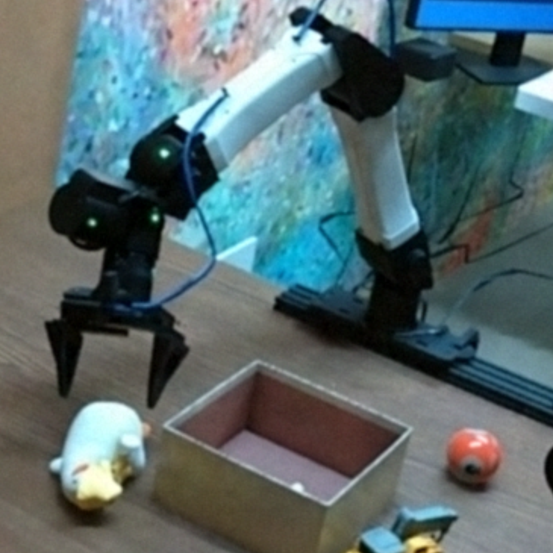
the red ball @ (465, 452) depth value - 158 centimetres
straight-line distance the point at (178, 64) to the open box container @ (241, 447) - 91 centimetres
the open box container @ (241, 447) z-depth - 159 centimetres
